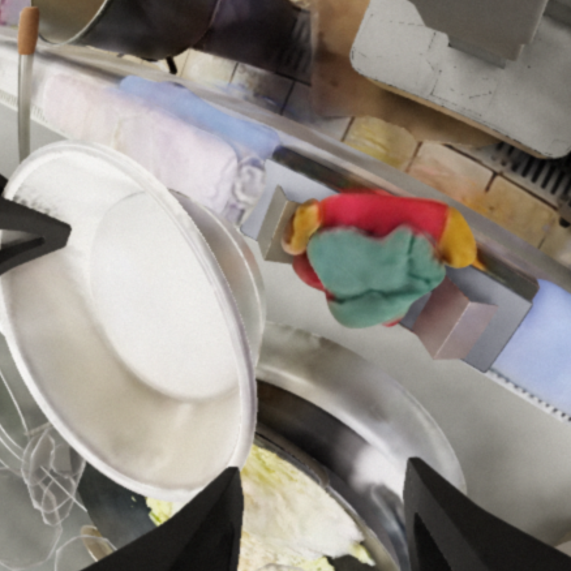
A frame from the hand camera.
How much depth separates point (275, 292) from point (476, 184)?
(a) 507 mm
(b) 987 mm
a

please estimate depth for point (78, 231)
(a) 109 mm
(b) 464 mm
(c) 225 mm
c

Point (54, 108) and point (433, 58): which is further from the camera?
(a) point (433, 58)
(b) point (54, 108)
a

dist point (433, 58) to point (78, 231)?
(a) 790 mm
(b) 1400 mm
a

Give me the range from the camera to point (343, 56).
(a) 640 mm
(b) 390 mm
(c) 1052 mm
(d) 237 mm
c

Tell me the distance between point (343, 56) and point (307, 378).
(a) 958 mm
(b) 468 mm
a

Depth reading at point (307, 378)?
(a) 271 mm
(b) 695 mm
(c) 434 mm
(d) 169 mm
c

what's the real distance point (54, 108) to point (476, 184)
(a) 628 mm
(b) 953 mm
b

